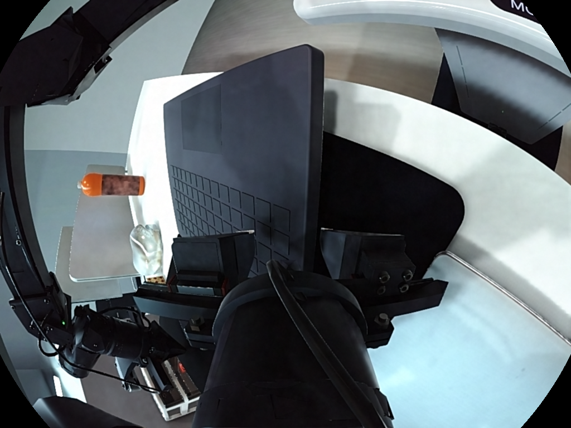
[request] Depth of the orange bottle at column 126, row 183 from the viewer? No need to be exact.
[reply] ~71 centimeters
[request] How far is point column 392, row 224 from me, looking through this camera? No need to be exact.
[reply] ~15 centimeters
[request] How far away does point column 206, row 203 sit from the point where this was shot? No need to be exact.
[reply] ~27 centimeters
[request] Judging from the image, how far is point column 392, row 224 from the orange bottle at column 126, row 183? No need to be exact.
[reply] ~92 centimeters
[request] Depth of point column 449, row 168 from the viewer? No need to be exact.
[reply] ~13 centimeters
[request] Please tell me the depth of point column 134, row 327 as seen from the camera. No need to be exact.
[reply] ~23 centimeters
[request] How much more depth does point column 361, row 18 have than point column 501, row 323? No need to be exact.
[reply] ~11 centimeters
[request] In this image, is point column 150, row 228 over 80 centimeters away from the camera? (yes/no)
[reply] No
